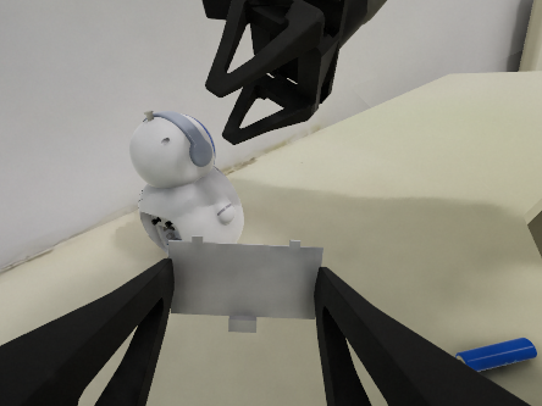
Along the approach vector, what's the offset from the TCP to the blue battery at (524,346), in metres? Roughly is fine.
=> 0.05 m
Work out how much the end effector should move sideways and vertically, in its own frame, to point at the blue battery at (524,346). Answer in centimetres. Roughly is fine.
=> 19 cm to the right, then 11 cm down
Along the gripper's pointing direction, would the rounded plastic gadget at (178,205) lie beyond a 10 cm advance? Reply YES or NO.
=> YES
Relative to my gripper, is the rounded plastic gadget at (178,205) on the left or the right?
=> Left
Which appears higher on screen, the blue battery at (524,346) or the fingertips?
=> The fingertips
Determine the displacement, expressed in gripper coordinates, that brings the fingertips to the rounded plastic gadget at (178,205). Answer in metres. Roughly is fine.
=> 0.08 m to the left, then 0.07 m down, then 0.19 m forward
